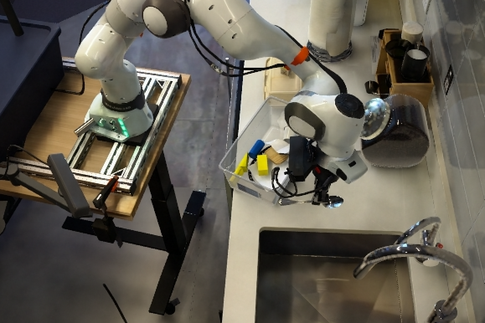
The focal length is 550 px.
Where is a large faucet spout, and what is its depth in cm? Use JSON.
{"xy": [372, 256], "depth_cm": 117.1}
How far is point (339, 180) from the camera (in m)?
1.688
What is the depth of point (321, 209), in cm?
163.0
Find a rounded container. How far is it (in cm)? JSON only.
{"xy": [406, 115], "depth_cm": 157.1}
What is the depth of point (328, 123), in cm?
121.4
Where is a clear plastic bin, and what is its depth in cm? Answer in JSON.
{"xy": [272, 113], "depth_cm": 180.5}
